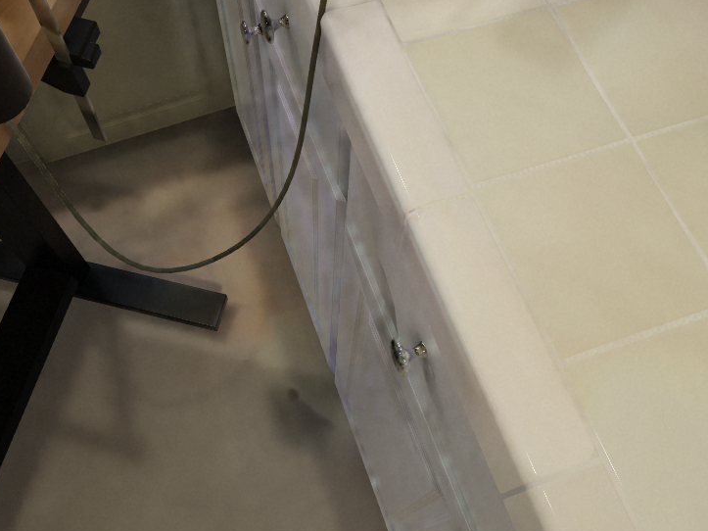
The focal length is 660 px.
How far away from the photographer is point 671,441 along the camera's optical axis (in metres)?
0.33

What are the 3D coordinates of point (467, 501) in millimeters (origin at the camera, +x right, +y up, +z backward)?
(86, -179, -501)

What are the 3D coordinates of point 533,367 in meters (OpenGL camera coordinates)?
(0.093, -0.053, -0.345)

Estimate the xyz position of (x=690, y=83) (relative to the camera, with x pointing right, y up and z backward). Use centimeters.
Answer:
(21.0, 11.3, -42.8)

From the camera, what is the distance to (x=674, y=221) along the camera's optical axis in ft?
1.26

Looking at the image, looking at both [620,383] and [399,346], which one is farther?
[399,346]

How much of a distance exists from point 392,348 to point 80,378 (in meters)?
0.95

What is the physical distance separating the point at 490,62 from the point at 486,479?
0.884 ft

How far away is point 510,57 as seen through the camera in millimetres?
431

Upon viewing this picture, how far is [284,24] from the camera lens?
0.61 metres

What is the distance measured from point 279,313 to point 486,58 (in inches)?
37.38

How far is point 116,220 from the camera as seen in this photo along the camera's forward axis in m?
1.39

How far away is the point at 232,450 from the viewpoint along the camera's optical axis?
47.45 inches

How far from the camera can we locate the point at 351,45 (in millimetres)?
428

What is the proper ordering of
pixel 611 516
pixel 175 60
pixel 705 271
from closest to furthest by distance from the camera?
pixel 611 516 < pixel 705 271 < pixel 175 60

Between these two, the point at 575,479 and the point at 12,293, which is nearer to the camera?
the point at 575,479

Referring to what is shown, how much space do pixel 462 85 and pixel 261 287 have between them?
0.97 metres

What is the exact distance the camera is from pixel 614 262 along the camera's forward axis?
1.224 ft

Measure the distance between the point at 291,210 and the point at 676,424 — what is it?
74.2 cm

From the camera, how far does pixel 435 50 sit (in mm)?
431

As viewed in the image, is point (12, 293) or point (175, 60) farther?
point (12, 293)

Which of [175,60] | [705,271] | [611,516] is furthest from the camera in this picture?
[175,60]

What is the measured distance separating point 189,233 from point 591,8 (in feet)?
3.50
